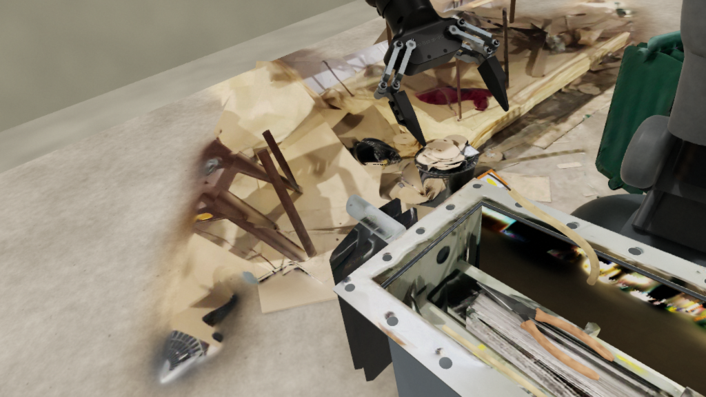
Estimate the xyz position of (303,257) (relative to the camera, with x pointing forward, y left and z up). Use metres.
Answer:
(1.518, 0.194, -0.229)

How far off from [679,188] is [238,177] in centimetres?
174.2

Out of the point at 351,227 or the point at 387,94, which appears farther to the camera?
the point at 351,227

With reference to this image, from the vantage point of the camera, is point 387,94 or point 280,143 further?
point 280,143

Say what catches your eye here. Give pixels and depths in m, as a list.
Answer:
- orange handled pliers (509, 305): 0.567 m
- grey rectangular metal housing (413, 326): 0.484 m
- cream curved wire (595, 269): 0.530 m

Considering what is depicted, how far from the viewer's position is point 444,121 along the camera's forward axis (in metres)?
2.024

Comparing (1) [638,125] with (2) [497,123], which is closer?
(1) [638,125]

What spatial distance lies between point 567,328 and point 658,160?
407 mm

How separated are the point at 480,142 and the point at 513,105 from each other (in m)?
0.354

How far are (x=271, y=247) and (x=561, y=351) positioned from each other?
4.076 ft

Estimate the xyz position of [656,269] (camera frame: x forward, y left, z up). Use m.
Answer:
(0.492, -0.382, -0.090)

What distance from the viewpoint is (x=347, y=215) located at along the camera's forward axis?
1.610m

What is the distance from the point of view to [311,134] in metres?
2.248

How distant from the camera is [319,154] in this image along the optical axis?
6.726ft

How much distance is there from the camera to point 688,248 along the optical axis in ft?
2.856

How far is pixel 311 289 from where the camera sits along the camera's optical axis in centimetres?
138.1

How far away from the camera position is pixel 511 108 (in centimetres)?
202.2

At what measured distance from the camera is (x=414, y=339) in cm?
46.9
